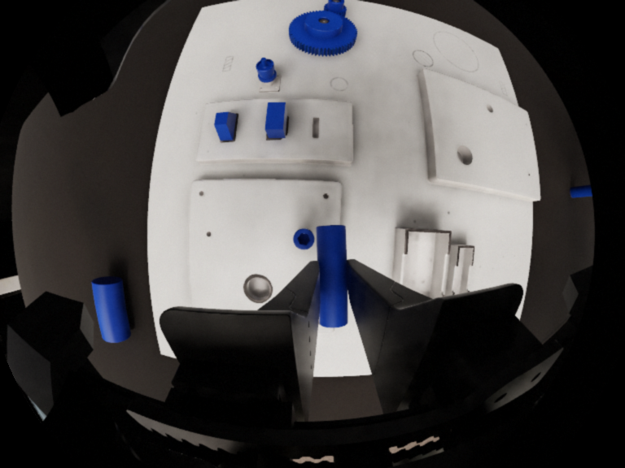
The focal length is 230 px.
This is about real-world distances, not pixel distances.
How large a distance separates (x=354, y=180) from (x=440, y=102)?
0.105 meters

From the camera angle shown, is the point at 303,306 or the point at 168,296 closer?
the point at 303,306

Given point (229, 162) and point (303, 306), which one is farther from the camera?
point (229, 162)

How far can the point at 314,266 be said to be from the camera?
0.329 ft

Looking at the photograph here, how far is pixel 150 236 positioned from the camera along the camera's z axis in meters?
0.160

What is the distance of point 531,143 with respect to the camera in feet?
0.496

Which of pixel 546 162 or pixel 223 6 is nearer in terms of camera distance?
pixel 223 6

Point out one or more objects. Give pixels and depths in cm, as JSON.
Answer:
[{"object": "large blue gear", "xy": [308, 33], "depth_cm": 14.6}, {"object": "blue block", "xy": [227, 123], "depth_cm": 13.5}, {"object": "small blue stepped cylinder", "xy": [267, 76], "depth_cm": 14.0}, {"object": "large blue cylinder", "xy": [116, 322], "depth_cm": 14.3}]

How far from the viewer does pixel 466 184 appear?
5.95 inches

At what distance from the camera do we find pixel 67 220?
0.529ft

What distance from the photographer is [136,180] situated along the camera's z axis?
163 mm

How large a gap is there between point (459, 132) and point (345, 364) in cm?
21.5

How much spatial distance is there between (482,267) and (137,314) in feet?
1.084

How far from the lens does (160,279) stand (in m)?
0.161

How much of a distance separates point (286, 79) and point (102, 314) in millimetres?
262

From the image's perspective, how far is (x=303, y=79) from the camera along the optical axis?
15.8 centimetres

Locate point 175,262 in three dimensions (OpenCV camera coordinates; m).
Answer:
(-0.111, 0.023, 0.161)

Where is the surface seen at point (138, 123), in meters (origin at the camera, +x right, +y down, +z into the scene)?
(-0.172, -0.109, 0.161)
